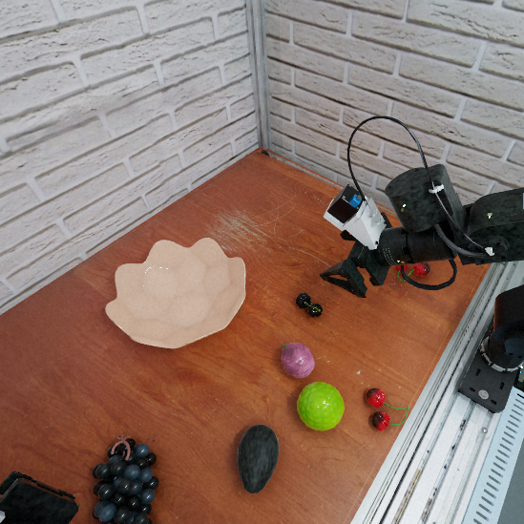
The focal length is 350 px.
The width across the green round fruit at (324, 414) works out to 7.0 cm.
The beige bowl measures 22.9 cm across.
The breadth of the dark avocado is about 5.5 cm.
